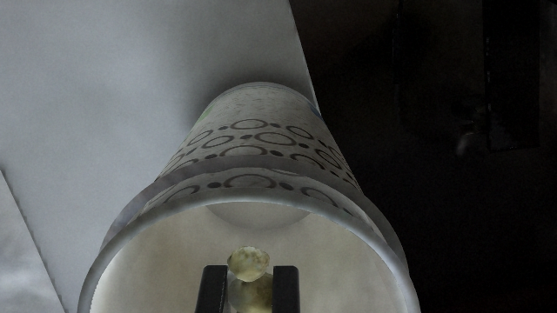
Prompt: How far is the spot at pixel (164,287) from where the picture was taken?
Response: 224mm

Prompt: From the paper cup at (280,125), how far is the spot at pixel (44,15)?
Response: 120mm

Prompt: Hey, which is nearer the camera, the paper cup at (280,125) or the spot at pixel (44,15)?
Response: The paper cup at (280,125)

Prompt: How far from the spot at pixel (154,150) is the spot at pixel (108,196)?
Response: 32mm

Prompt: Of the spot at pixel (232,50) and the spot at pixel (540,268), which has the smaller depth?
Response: The spot at pixel (232,50)

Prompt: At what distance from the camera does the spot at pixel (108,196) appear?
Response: 302mm

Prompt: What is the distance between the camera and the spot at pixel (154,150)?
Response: 293mm

